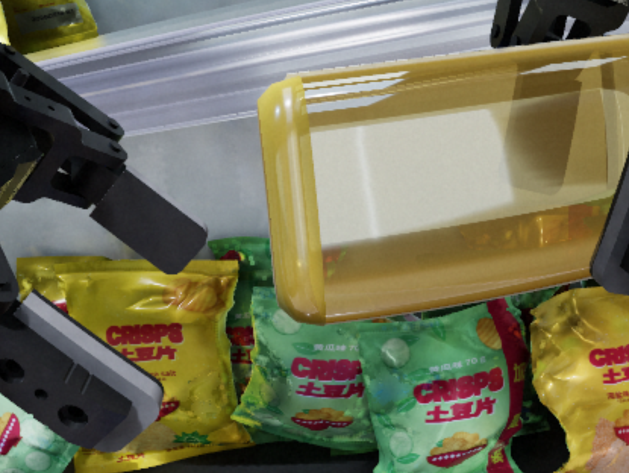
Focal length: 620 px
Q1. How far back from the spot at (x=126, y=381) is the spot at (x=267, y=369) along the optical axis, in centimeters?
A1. Around 41.3 centimeters, I think.

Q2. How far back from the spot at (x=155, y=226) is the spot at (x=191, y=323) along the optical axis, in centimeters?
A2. Around 38.3 centimeters, I think.

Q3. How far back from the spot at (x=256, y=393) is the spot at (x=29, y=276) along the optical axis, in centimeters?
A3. Around 12.4 centimeters, I think.

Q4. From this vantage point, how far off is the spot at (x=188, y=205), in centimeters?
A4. Maybe 66.8 centimeters.

